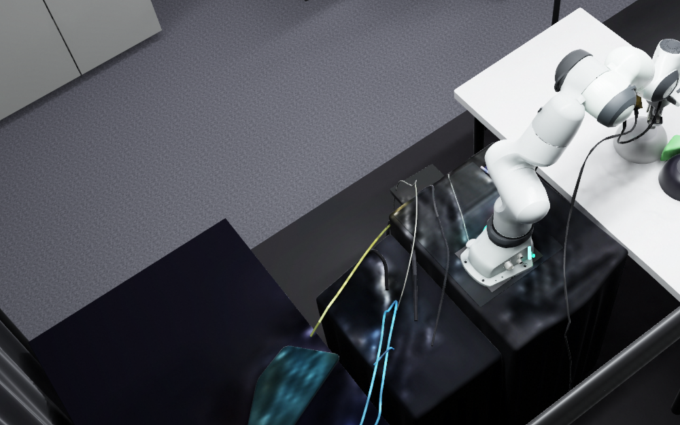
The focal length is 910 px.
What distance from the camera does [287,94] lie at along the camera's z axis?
4208mm

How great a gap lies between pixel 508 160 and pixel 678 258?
685 millimetres

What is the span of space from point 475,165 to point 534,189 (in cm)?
55.1

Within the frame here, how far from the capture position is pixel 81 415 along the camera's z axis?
2651mm

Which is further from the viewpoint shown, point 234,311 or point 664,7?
point 664,7

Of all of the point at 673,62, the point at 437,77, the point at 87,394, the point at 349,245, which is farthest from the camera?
the point at 437,77

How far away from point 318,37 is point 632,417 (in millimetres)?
2271

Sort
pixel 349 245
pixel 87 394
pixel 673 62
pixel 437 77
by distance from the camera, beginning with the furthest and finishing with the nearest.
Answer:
pixel 437 77 → pixel 349 245 → pixel 87 394 → pixel 673 62

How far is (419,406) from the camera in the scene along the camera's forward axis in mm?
2525

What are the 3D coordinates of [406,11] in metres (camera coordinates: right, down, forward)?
(0.325, -0.975, 4.424)

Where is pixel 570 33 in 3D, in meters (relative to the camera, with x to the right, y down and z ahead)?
(0.815, -0.631, 3.222)

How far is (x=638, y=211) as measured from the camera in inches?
109.60

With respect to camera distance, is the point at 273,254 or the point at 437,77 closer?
the point at 273,254

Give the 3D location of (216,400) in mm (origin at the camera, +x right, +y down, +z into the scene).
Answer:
(-355, 540, 2630)

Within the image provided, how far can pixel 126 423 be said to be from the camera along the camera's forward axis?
262.2 centimetres

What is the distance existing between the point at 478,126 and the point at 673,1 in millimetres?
1629

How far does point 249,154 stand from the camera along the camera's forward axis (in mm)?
4035

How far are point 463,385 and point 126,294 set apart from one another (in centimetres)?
108.2

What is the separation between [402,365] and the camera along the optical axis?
102.52 inches

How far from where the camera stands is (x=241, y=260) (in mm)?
2888

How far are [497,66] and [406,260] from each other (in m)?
0.828

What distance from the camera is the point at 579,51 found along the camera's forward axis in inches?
88.70

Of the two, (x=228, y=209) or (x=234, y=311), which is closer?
(x=234, y=311)
